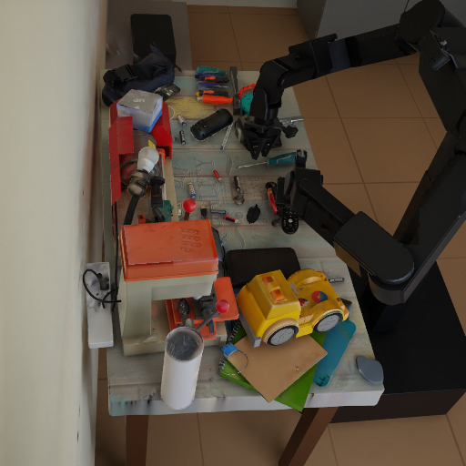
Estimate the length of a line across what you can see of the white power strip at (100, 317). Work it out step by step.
Real size ≈ 5.6 cm
Opposite edges: (87, 319), (111, 317)
Apparent size = sqrt((111 - 87)^2 + (319 - 317)^2) = 24 px
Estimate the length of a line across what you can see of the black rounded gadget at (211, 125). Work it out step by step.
Real size ≈ 5.9 cm
Opposite edges: (206, 116), (216, 133)
Apparent size = sqrt((216 - 206)^2 + (133 - 116)^2) = 20 px
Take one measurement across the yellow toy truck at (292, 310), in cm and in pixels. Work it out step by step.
Real size ≈ 16.1 cm
Opposite edges: (280, 270), (300, 336)
Apparent size = sqrt((300 - 280)^2 + (336 - 270)^2) = 69 px
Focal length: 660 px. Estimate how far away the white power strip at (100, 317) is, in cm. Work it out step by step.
Distance from the camera = focal length * real size / apparent size = 660 * 5.6 / 24 = 154.0 cm
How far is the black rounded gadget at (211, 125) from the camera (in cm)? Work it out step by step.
Distance from the camera = focal length * real size / apparent size = 660 * 5.9 / 20 = 194.7 cm
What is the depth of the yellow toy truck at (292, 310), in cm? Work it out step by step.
Distance from the camera = focal length * real size / apparent size = 660 * 16.1 / 69 = 154.0 cm
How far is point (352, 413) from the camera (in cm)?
223.3
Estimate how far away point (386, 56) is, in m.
1.74
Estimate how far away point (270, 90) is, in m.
1.75
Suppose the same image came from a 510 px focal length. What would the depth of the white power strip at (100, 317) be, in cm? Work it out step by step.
Distance from the camera = focal length * real size / apparent size = 510 * 5.6 / 24 = 119.0 cm
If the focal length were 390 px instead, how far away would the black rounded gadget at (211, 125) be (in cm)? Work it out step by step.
Distance from the camera = focal length * real size / apparent size = 390 * 5.9 / 20 = 115.0 cm
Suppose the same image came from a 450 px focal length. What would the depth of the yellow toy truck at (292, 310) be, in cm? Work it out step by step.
Distance from the camera = focal length * real size / apparent size = 450 * 16.1 / 69 = 105.0 cm
